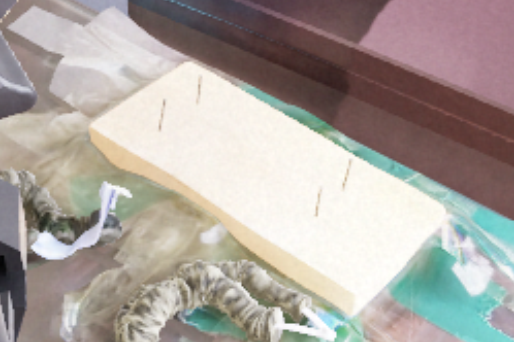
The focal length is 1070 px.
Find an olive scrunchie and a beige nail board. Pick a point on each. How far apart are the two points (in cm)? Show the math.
Olive scrunchie: pixel (184, 291), depth: about 51.2 cm
Beige nail board: pixel (277, 211), depth: about 55.0 cm
Gap in the image plane: about 5.4 cm
Depth gap = 55.0 - 51.2 = 3.8 cm
Total distance = sqrt(gap in the image plane^2 + depth gap^2) = sqrt(5.4^2 + 3.8^2) = 6.6 cm
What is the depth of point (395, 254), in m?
0.54
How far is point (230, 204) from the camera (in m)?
0.55
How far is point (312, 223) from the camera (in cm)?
54.6
